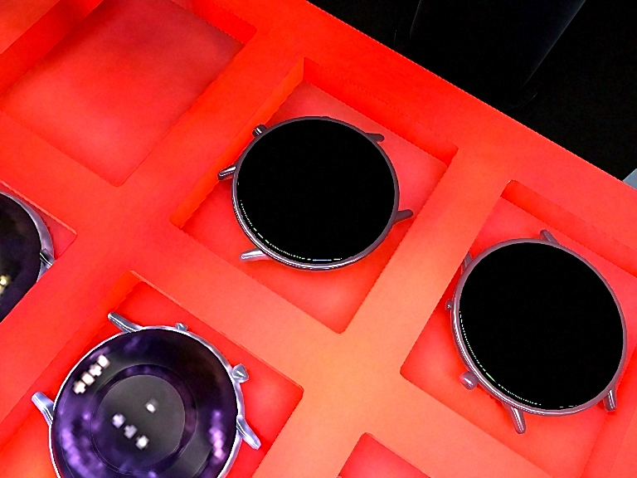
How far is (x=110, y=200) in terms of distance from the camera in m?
0.134

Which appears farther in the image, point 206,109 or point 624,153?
point 624,153

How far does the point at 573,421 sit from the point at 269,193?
9.7 centimetres

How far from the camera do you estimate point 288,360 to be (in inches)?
4.86

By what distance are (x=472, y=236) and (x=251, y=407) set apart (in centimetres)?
7.1

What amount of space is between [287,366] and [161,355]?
3.0 cm

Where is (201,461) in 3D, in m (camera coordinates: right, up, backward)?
(-0.026, -0.049, -0.116)

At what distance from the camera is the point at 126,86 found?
158 millimetres

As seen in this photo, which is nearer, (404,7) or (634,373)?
(634,373)

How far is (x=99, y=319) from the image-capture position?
5.13 inches

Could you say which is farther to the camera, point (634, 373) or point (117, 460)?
point (634, 373)

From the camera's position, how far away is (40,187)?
0.438 feet

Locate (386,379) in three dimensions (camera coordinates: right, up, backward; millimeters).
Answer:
(16, -33, -124)

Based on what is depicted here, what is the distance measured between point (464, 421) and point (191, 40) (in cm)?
13.5

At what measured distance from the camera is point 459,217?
0.456 feet

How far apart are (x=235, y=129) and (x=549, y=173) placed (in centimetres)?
8.7

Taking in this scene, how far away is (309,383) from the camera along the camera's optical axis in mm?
122

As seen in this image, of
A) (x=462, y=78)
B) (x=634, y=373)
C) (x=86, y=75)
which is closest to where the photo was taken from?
(x=634, y=373)

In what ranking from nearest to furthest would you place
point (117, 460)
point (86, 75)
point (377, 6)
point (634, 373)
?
1. point (117, 460)
2. point (634, 373)
3. point (86, 75)
4. point (377, 6)

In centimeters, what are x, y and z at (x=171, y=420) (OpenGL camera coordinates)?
(-3.3, -4.1, -11.8)

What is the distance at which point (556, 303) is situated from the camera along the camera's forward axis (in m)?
0.133

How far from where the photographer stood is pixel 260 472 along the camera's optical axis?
0.115 metres
